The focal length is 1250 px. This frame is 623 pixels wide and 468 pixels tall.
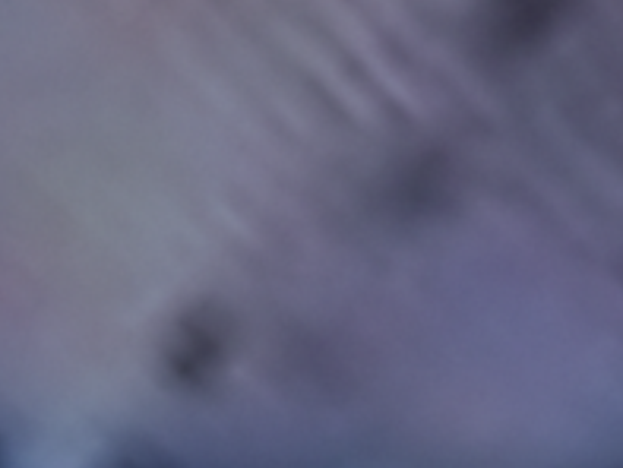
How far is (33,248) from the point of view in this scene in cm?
7.1

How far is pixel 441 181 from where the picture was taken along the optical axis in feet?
0.224

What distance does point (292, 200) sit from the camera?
0.226 ft

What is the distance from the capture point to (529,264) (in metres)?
0.070

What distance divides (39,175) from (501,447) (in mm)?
31

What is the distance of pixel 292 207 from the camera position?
0.227 ft

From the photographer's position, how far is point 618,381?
7.3cm

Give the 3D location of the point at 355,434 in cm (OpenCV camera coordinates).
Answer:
(0.3, 1.2, 7.5)

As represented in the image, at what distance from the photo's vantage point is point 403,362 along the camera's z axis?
0.238 feet

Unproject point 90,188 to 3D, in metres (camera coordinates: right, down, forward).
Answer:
(-0.012, -0.002, 0.069)

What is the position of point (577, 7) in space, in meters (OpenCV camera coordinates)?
(0.014, -0.012, 0.064)

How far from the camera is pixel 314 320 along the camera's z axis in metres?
0.072

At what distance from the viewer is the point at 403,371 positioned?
73 mm
